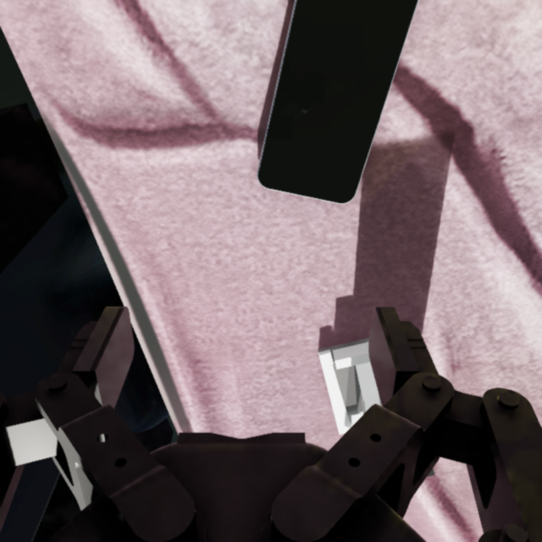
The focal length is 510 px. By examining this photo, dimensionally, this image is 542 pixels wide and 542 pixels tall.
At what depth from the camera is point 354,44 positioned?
12.42 inches

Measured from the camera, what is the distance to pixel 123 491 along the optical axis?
0.102m

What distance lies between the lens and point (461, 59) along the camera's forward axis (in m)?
0.329

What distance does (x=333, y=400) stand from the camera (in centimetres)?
45.9

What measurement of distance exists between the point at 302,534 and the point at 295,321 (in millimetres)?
335

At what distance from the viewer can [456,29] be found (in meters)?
0.320

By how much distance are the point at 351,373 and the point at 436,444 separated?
0.307 m

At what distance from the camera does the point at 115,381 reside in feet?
0.541

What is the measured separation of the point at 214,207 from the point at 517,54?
22.4 cm

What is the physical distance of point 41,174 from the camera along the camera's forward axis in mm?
699

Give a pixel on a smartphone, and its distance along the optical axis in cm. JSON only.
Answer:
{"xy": [349, 66], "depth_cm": 32.2}

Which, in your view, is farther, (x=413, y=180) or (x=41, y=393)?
(x=413, y=180)

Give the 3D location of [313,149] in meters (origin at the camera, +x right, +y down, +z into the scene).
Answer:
(0.029, -0.082, 0.347)

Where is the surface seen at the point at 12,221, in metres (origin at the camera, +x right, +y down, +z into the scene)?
(-0.306, -0.059, 0.610)

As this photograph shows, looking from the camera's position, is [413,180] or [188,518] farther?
[413,180]

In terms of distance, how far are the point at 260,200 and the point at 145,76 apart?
0.372 feet

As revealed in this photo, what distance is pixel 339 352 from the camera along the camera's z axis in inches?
16.97

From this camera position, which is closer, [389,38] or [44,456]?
[44,456]
